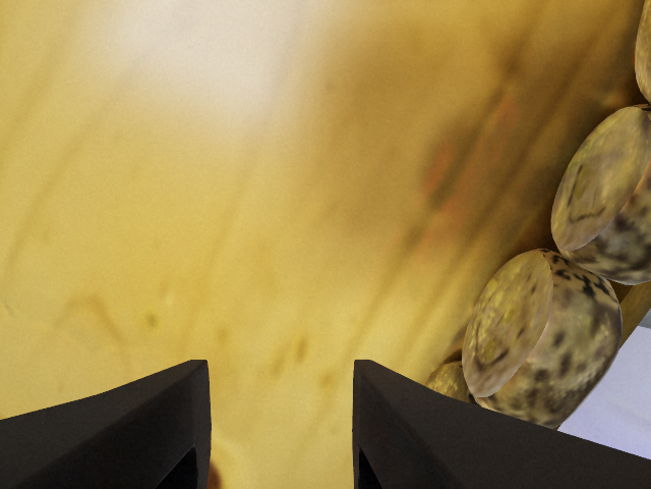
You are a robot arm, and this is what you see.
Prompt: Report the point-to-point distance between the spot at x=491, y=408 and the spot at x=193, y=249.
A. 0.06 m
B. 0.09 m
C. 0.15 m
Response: B. 0.09 m

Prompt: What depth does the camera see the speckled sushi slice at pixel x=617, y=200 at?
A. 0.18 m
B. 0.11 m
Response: A. 0.18 m

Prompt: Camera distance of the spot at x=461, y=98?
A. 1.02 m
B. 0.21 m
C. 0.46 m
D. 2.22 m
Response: B. 0.21 m

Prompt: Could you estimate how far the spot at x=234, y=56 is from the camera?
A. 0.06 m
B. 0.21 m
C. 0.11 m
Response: B. 0.21 m

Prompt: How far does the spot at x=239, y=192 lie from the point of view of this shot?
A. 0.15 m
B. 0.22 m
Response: B. 0.22 m

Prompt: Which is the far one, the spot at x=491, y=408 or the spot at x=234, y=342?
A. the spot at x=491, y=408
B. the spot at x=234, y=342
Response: B. the spot at x=234, y=342

